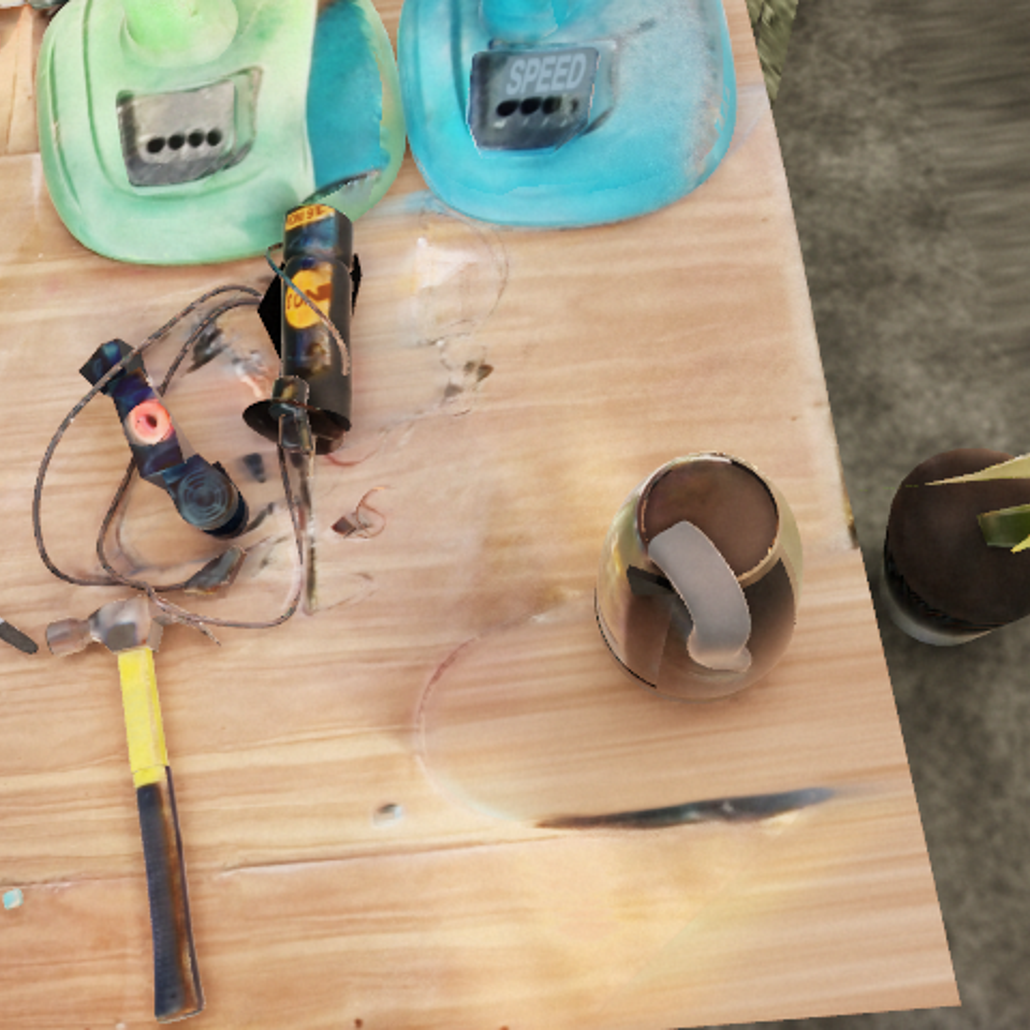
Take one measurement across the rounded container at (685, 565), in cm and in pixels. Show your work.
Real size ≈ 14.1 cm
Edges: (597, 578), (802, 578)
Size in the image = 802 − 597 = 205 px
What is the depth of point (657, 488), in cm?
75.1
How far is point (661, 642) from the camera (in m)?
0.787
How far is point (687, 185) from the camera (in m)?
1.064
